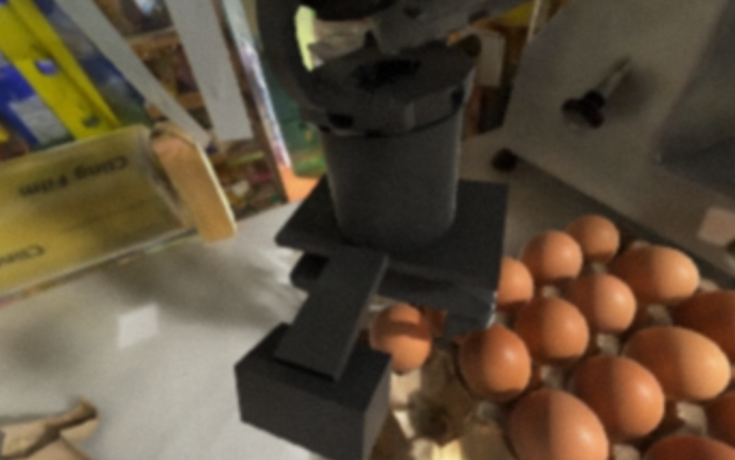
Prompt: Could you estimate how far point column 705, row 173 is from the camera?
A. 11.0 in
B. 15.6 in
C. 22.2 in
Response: A. 11.0 in

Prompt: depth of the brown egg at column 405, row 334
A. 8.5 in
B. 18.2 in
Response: A. 8.5 in

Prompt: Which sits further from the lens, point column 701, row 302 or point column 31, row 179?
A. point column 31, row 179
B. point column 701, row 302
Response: A. point column 31, row 179

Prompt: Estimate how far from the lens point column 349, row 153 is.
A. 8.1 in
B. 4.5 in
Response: B. 4.5 in

